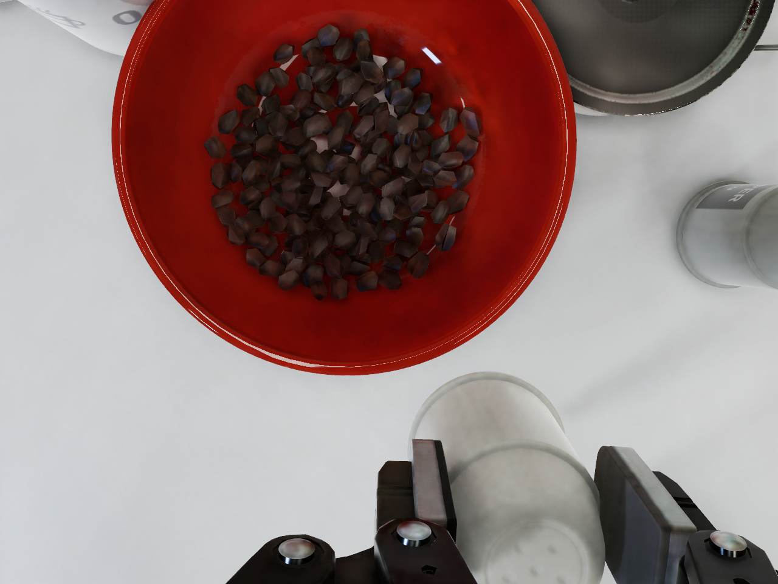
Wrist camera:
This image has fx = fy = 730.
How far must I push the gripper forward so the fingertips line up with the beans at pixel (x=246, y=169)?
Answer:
Approximately 14.9 centimetres.
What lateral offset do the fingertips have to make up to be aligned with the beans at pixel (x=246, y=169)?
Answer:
Close to 8.4 centimetres to the left.
